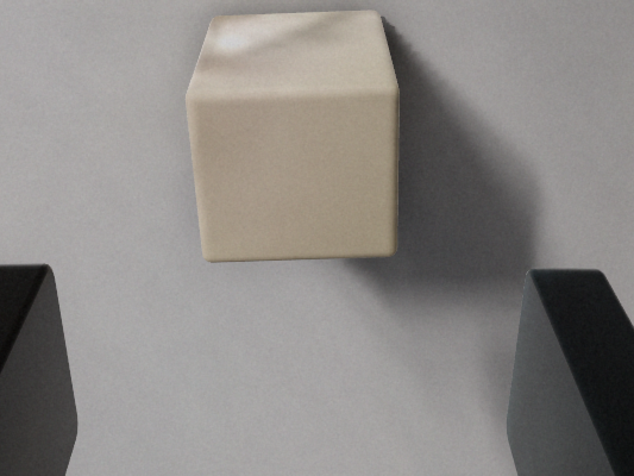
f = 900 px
**Question:** How far back from the lens is pixel (482, 113)? (in centimetres)
**Answer:** 16.8 cm

**Question:** Identify whichever of pixel (232, 474) and pixel (142, 113) lies farther from the camera.
**Answer:** pixel (232, 474)

**Question:** Would you say pixel (220, 305) sits under 8 cm away from the camera?
**Answer:** no

**Question:** the depth at pixel (220, 160)? (in centimetres)
**Answer:** 12.8 cm

**Question:** Say how far pixel (232, 474) is from pixel (220, 305). (in centimetres)
**Answer:** 4.8 cm

